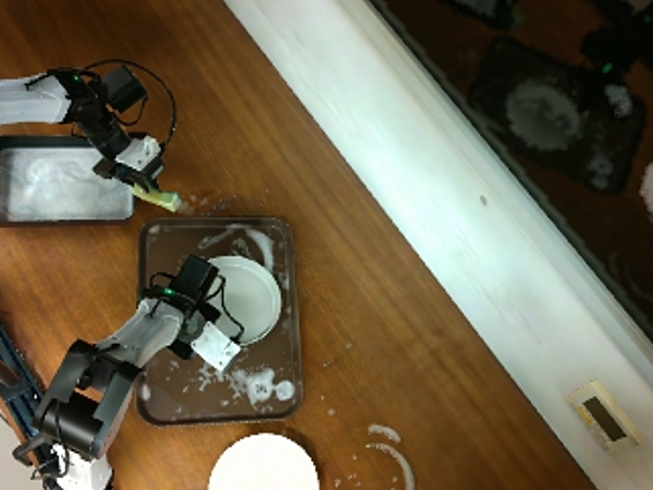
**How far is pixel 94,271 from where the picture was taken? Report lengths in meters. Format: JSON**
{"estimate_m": 1.52}

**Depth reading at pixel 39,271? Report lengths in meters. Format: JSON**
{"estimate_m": 1.50}

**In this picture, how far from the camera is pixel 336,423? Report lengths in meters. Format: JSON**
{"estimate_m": 1.46}

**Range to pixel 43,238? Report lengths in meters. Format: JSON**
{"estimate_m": 1.53}

